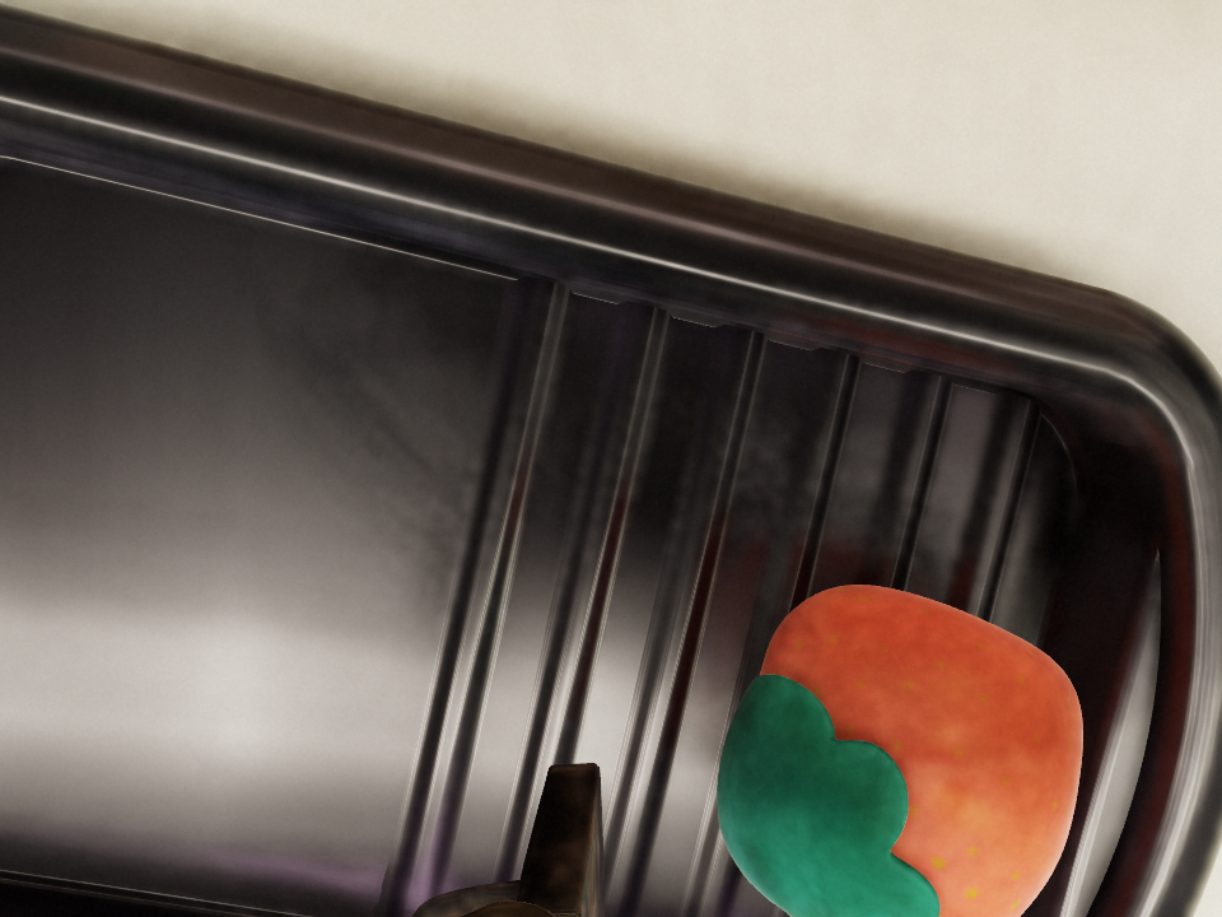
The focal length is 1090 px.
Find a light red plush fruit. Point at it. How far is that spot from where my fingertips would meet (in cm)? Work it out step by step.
Where the fingertips would meet: at (892, 779), depth ≈ 16.4 cm
Light red plush fruit: at (815, 795), depth ≈ 15.6 cm
Forward = object depth - fingertip depth = 15.6 - 16.4 = -0.8 cm
Right of the fingertips ≈ -1.3 cm
Down from the fingertips ≈ 0.0 cm
Total distance = √(forward² + right² + down²) = √((-0.8)² + (-1.3)² + 0.0²) = 1.5 cm
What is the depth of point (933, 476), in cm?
19.7
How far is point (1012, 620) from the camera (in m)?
0.203
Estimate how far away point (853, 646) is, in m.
0.160
